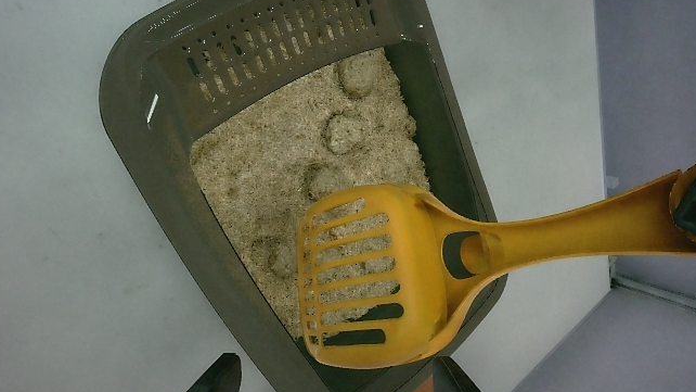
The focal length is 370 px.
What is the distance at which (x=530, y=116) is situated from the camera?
0.529 m

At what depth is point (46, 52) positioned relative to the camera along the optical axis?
9.53 inches

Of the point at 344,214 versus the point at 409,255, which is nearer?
the point at 409,255

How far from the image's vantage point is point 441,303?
7.40 inches

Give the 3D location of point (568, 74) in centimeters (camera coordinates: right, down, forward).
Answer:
(32.9, -18.2, 55.9)

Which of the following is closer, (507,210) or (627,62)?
(507,210)

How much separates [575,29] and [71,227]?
0.661 metres

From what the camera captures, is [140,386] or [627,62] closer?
[140,386]

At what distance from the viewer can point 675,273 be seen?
723 millimetres

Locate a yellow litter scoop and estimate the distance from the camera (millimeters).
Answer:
(426, 323), 179 millimeters

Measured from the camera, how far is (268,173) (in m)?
0.319

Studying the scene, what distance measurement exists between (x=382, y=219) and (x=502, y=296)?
0.296 meters

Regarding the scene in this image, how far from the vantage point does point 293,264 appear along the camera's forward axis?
1.116 ft

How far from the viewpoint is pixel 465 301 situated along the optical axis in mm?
177

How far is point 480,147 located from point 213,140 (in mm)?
339

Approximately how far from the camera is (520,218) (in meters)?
0.560

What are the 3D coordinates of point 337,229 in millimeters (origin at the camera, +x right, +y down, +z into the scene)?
(-11, 33, 368)

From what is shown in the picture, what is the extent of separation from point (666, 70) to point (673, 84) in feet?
0.083
